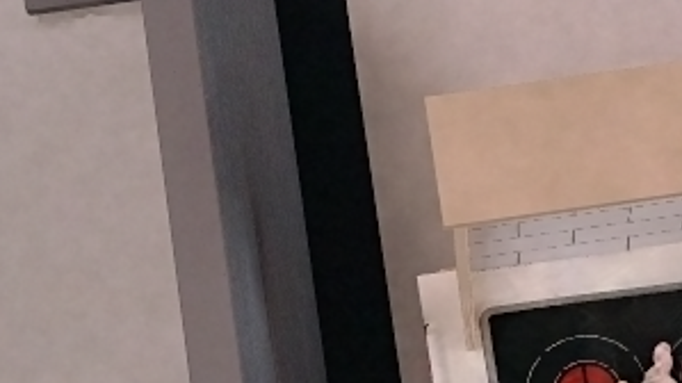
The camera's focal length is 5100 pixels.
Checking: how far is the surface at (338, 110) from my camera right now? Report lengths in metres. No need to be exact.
Roughly 5.3 m
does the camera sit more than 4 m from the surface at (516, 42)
Yes
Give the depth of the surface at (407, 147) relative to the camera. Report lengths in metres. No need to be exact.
Roughly 5.3 m
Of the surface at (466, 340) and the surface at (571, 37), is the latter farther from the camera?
Yes
